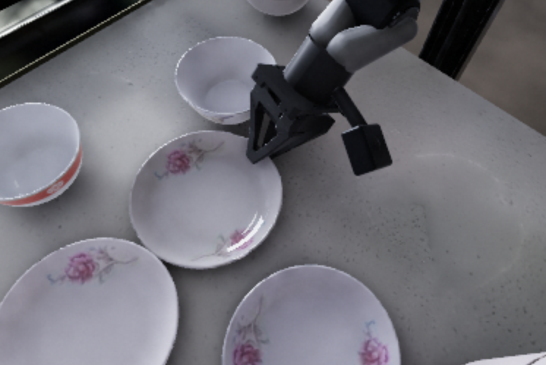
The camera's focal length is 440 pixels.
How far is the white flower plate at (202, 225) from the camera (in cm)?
43.7
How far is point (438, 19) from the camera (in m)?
0.928
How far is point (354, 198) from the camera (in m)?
0.484
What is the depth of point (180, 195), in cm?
46.0
